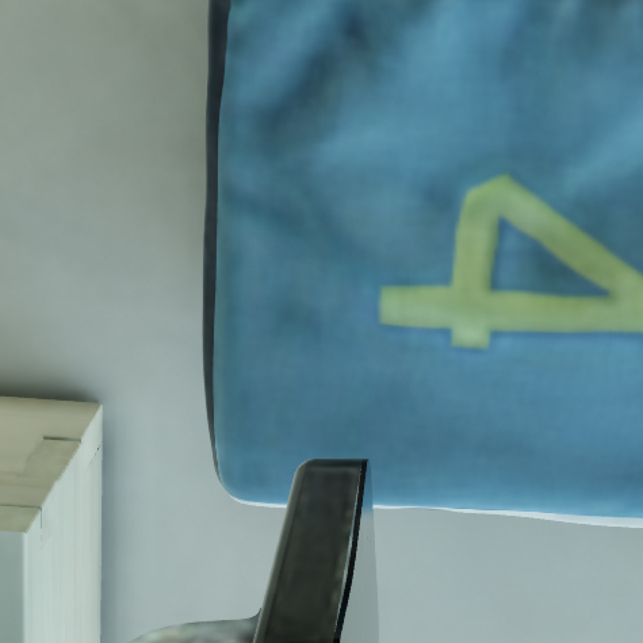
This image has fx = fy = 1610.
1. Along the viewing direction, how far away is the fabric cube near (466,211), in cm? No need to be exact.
I'd estimate 21 centimetres.
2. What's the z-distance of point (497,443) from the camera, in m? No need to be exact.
The depth is 0.22 metres.
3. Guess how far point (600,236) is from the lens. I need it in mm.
Somewhere near 211 millimetres.
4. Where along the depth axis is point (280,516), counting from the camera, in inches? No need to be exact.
Approximately 13 inches.
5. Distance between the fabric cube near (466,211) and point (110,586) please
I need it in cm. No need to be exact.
About 15 centimetres apart.
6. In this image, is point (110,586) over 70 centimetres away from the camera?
No
